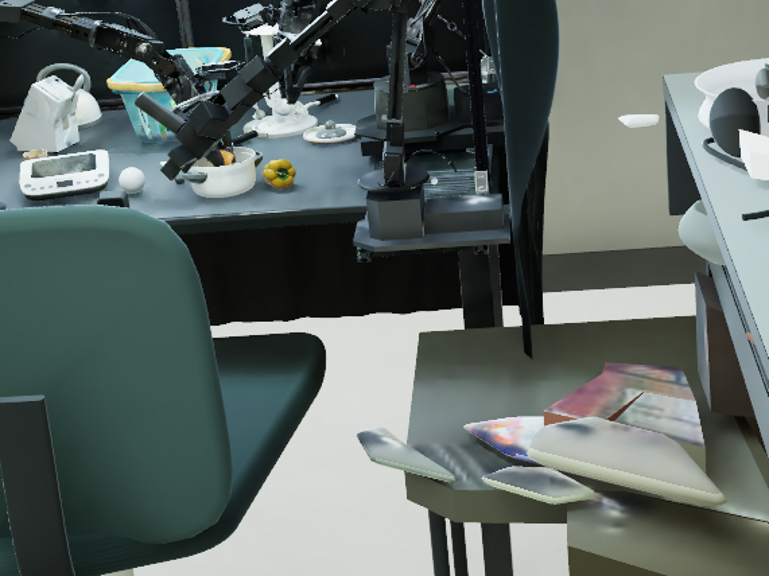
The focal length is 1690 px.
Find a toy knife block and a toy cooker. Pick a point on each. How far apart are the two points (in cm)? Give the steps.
Toy knife block: at (38, 113), depth ≈ 313.9 cm
Toy cooker: at (80, 178), depth ≈ 287.9 cm
Offset in the image plane ≈ 17.7 cm
Depth offset = 313.9 - 287.9 = 26.0 cm
Straight-line distance = √(offset in the image plane² + depth offset²) = √(17.7² + 26.0²) = 31.5 cm
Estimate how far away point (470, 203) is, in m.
2.444
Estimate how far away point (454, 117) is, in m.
2.939
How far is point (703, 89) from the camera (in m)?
2.114
